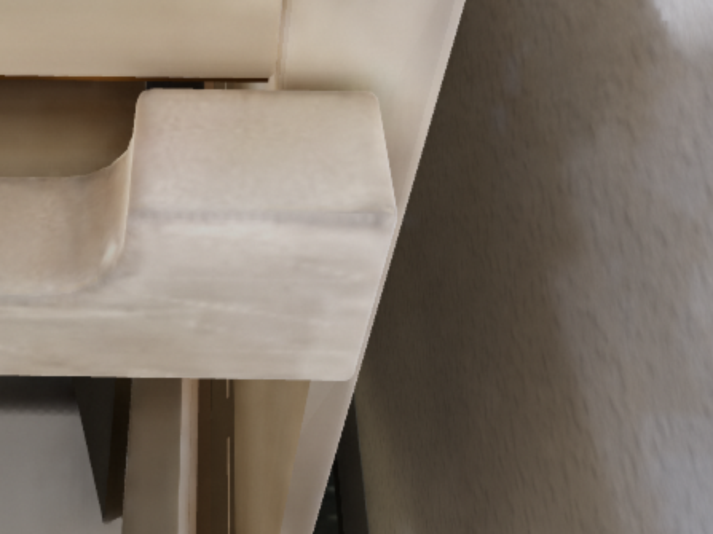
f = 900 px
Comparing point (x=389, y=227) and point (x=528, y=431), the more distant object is point (x=528, y=431).
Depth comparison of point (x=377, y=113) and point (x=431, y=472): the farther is point (x=431, y=472).
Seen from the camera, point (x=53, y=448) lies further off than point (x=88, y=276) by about 13.4 cm.
